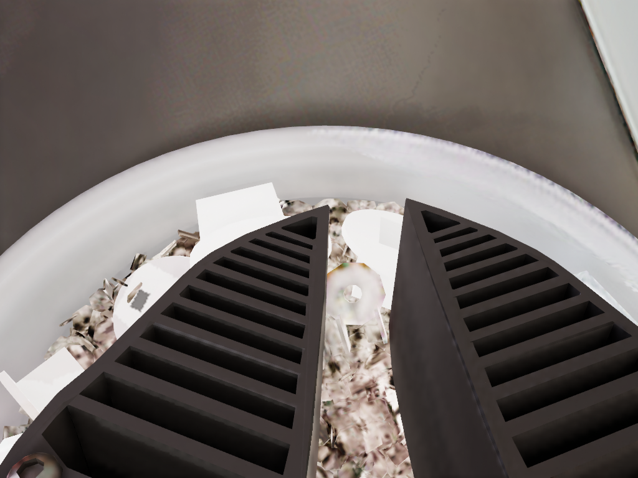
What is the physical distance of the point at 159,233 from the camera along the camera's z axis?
0.165m

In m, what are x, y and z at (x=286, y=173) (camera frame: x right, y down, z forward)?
(-0.009, -0.017, 0.148)

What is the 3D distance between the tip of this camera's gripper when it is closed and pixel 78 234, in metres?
0.087

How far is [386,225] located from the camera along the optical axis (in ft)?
0.513

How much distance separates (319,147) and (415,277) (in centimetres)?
7.1

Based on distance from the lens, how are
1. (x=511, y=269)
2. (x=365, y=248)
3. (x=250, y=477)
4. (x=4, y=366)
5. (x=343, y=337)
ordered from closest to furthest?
(x=250, y=477) → (x=511, y=269) → (x=343, y=337) → (x=365, y=248) → (x=4, y=366)

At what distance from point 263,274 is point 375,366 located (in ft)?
0.362

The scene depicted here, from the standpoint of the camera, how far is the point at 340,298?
9.0 centimetres

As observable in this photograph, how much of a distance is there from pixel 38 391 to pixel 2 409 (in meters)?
0.035

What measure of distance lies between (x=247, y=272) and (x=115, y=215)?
0.086 m

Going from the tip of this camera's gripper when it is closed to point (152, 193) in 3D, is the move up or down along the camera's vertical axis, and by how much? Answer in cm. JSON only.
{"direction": "up", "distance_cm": 1.8}

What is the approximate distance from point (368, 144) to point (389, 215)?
0.030 metres

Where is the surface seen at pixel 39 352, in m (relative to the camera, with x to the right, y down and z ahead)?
(-0.083, 0.034, 0.169)

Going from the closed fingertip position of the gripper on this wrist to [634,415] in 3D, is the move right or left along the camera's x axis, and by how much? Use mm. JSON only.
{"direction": "right", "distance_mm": 23}

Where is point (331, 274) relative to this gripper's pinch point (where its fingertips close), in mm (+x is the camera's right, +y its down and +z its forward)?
(-4, -1, 8)

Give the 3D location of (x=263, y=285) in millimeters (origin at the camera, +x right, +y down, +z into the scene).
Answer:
(-6, 5, 61)

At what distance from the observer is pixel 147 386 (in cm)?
5.0

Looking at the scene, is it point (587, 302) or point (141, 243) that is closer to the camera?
point (587, 302)

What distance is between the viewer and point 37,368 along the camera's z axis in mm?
144

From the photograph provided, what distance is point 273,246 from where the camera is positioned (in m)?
0.068

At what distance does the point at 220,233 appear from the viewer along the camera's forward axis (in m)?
0.132

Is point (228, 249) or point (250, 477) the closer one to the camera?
point (250, 477)

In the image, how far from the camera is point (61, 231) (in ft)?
0.444

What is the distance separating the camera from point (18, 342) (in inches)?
6.19

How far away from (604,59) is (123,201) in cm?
14.3

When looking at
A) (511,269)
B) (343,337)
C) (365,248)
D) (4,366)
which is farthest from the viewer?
(4,366)

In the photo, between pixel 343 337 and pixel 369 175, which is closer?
pixel 343 337
